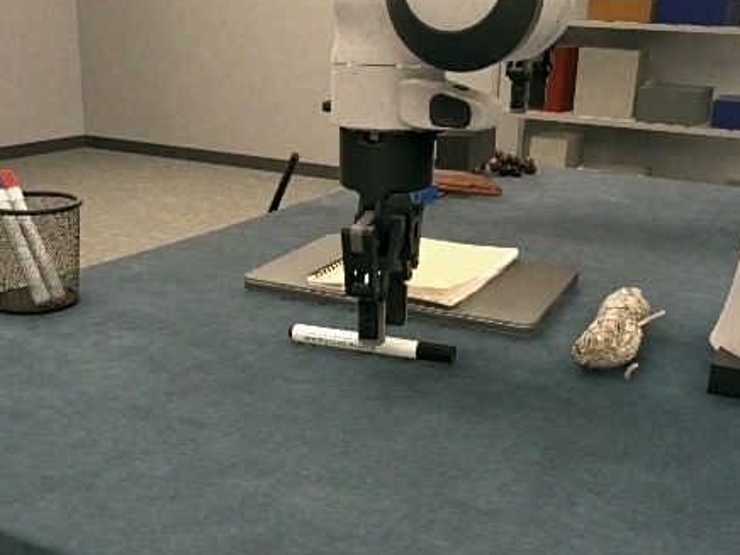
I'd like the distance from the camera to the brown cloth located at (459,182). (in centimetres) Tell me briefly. 146.8 centimetres.
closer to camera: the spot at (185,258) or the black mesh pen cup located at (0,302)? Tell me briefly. Closer: the black mesh pen cup located at (0,302)
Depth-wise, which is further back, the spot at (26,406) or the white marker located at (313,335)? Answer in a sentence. That's the white marker located at (313,335).
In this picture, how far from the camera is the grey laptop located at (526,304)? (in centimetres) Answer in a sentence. The camera is 89.0 centimetres from the grey laptop located at (526,304).
